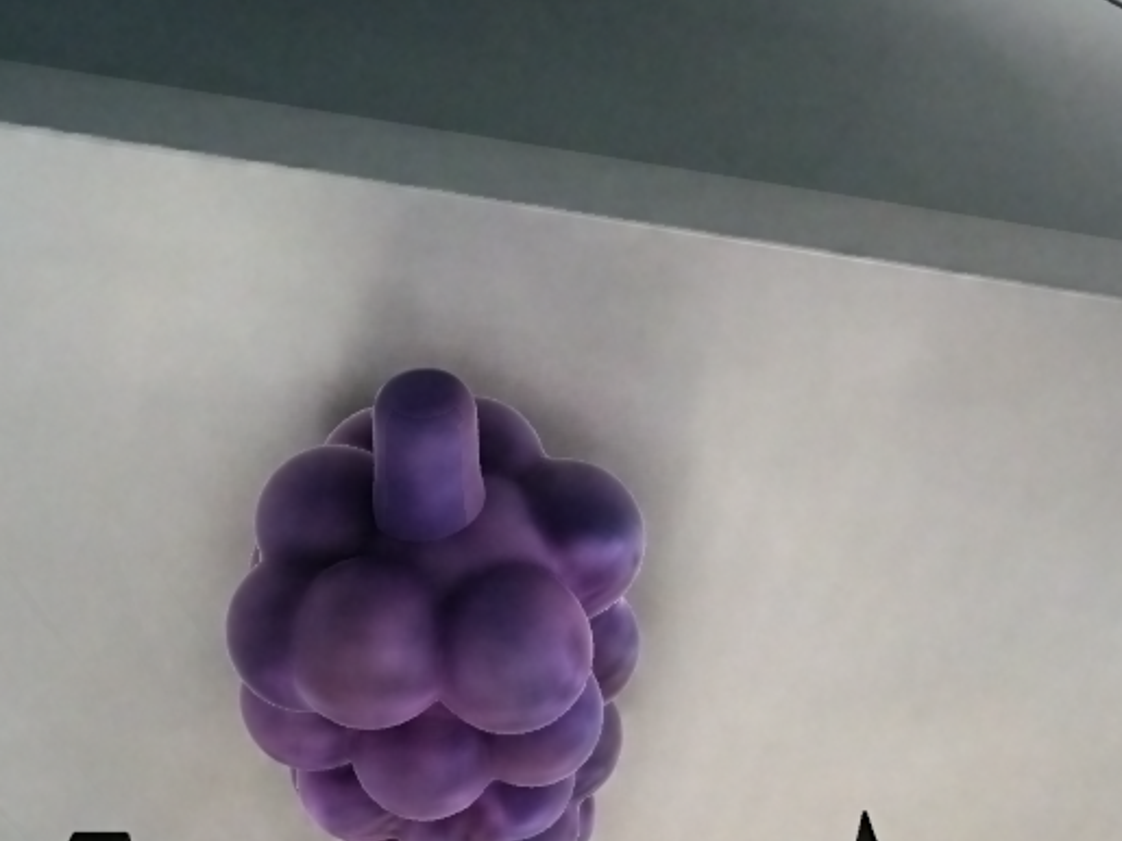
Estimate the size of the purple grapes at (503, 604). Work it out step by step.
Physical size ≈ 4.5 cm
Opposite edges: (292, 785), (633, 494)
Apparent size = √((633 − 292)² + (785 − 494)²) = 448 px
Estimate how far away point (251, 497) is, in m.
0.15
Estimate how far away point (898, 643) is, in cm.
15.7
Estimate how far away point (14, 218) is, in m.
0.13
